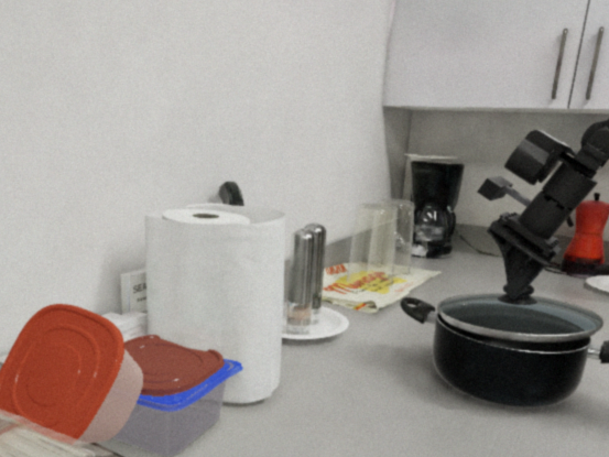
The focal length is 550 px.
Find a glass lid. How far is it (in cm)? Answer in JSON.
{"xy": [526, 312], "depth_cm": 84.7}
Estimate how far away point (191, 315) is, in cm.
81.3
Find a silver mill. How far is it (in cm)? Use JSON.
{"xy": [297, 318], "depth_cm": 111.8}
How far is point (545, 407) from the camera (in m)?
0.88
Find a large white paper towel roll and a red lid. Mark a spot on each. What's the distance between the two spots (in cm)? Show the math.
Large white paper towel roll: pixel (240, 268), depth: about 77.4 cm
Red lid: pixel (174, 371), depth: about 74.5 cm
Difference across the image: about 16.7 cm
Depth difference = 77.4 - 74.5 = 2.9 cm
Straight-line distance = sqrt(difference across the image^2 + depth difference^2) = sqrt(16.7^2 + 2.9^2) = 16.9 cm
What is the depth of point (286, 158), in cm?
129.9
